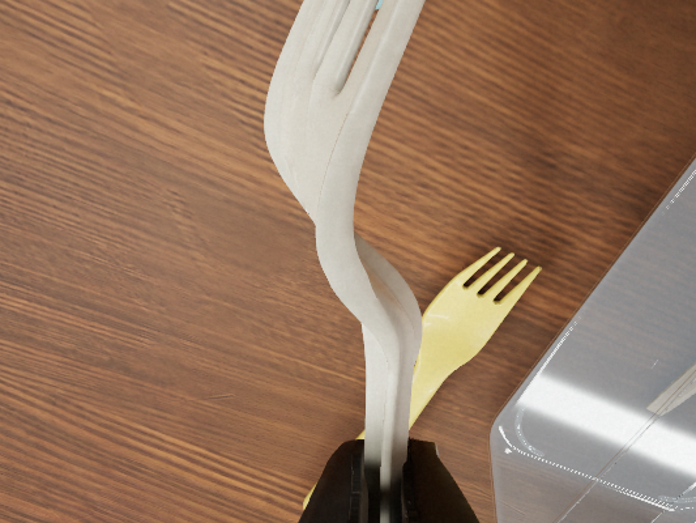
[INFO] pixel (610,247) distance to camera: 20.4 cm
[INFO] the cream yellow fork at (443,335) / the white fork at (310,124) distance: 17.6 cm
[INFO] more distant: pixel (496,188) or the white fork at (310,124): pixel (496,188)
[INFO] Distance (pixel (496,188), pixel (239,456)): 15.8 cm
